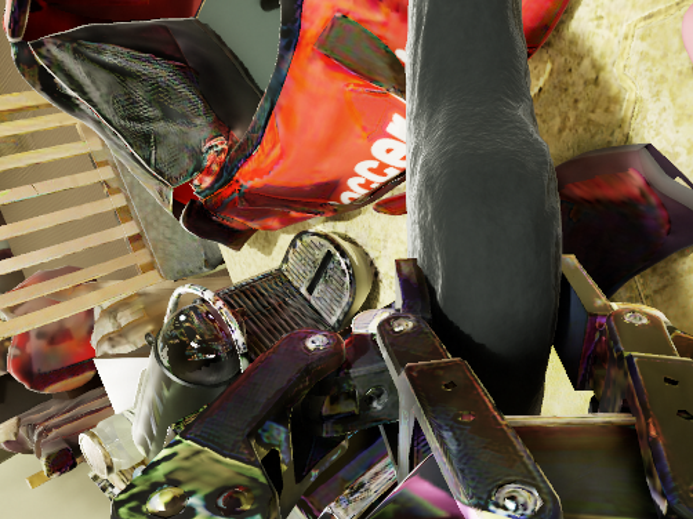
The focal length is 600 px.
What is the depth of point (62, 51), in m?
0.547
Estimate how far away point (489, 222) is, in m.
0.136
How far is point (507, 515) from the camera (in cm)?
7.4
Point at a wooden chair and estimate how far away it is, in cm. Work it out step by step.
Position in the image: (159, 258)
Edge pixels: (30, 117), (93, 307)
Size in pixels = √((93 − 30)² + (307 − 117)²) = 200 px
True size ≈ 39.9 cm
Distance from the camera = focal length × true size ÷ size in pixels = 600 × 39.9 ÷ 200 = 119.7 cm
